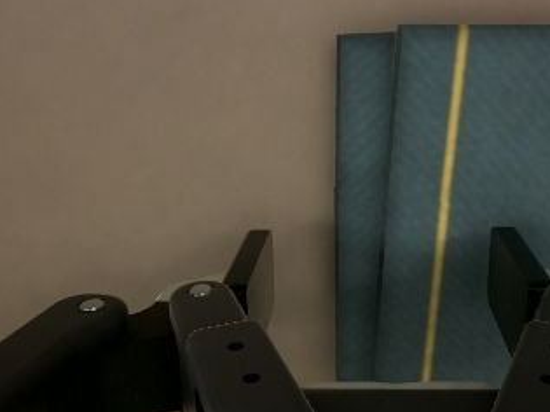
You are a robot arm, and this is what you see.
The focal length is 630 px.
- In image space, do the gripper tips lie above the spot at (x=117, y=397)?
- yes
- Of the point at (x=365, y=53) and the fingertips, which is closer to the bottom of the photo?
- the fingertips
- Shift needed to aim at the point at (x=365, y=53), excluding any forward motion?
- 0 centimeters left, 5 centimeters up
